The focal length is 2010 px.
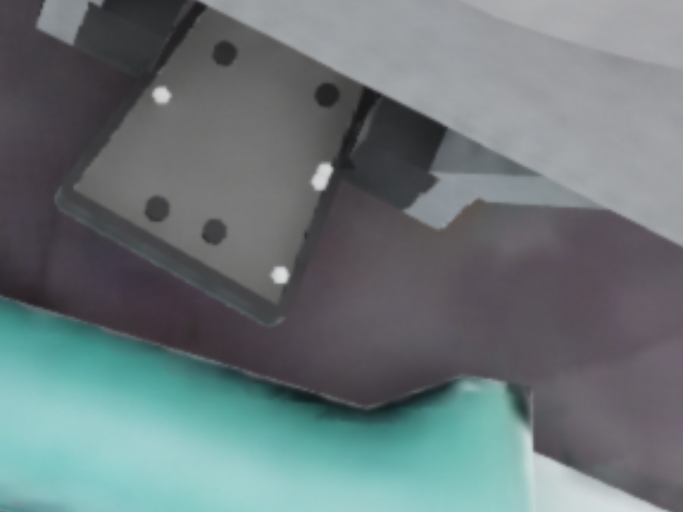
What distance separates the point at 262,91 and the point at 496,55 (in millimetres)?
67

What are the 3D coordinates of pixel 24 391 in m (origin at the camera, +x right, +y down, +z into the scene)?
(-0.037, 0.016, 0.231)

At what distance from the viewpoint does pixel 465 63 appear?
0.177 meters

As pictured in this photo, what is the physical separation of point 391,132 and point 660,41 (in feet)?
0.373

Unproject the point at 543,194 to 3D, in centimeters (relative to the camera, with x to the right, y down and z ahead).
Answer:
(2.2, -0.7, 21.6)

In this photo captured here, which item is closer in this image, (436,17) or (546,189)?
(436,17)

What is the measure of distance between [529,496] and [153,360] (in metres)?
0.049

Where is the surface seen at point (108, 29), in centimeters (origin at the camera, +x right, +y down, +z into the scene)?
(-2.6, -2.5, 22.5)

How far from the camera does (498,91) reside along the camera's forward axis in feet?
0.589

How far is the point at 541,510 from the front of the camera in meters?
0.249

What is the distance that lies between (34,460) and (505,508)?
0.057 m

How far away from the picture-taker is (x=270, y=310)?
22.8 centimetres

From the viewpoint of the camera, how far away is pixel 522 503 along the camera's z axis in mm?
243

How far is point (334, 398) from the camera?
24.3 cm

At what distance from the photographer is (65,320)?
0.774 ft

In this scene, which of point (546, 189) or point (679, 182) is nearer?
point (679, 182)

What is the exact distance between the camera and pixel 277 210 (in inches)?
9.22

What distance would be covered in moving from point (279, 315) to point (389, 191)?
2.0 cm

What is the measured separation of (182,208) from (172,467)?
0.030 meters

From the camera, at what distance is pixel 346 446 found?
0.239m
